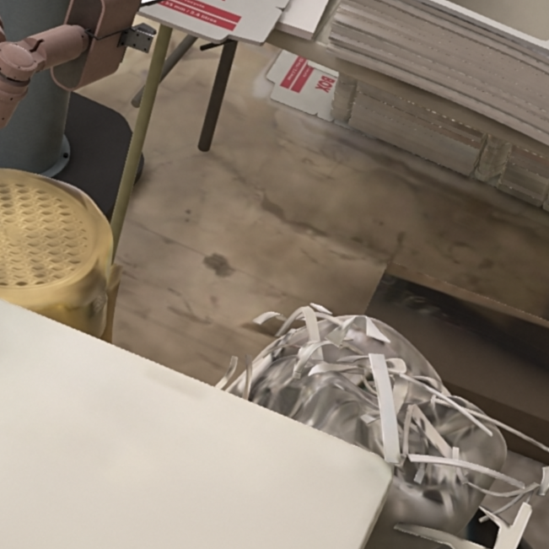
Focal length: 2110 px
**Depth ordering question: the surface at (67, 379) in front of the flattened takeaway box at (312, 94) relative to the camera?
A) No B) Yes**
B

**How far off is the surface at (159, 306) from whoever took this picture?
A) 3.79 m B) 2.04 m**
A

**How far from the camera would you say the surface at (438, 434) is?
A) 0.83 m B) 5.07 m C) 1.52 m D) 2.77 m**
D

**Which of the surface at (167, 406) and the surface at (325, 223) is the camera farther from?
A) the surface at (325, 223) B) the surface at (167, 406)**
A

